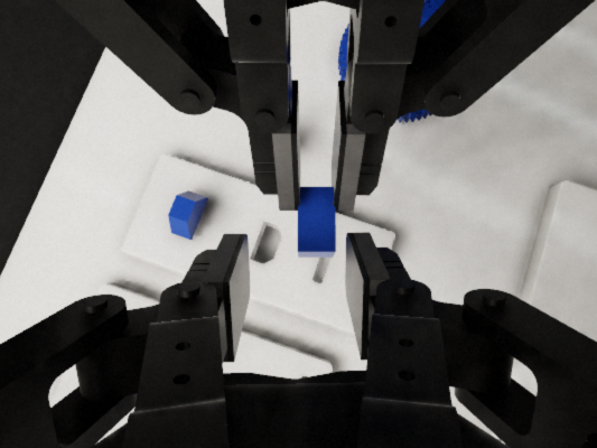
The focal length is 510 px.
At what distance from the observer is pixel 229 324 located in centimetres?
12.4

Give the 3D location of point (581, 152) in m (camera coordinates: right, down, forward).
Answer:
(0.140, -0.035, 0.246)

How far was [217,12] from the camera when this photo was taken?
262mm

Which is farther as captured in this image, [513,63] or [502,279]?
[502,279]

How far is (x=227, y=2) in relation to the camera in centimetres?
9.9

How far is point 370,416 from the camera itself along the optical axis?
63 millimetres

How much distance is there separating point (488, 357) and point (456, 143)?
0.533ft

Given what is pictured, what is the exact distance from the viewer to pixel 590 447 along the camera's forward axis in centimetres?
7.7

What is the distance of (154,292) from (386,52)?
17.0cm

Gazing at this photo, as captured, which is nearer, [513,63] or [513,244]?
[513,63]

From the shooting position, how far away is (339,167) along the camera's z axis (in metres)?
0.146

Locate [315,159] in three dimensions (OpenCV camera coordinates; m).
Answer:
(0.008, -0.031, 0.247)

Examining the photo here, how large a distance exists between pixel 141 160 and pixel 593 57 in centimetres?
23.3

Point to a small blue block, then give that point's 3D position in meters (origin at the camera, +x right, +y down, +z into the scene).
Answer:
(186,210), at (-0.048, -0.006, 0.218)

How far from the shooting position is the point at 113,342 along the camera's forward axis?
0.105 metres

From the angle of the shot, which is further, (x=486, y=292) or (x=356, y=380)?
(x=486, y=292)

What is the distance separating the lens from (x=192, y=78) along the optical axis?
0.120 metres

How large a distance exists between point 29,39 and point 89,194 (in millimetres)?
93
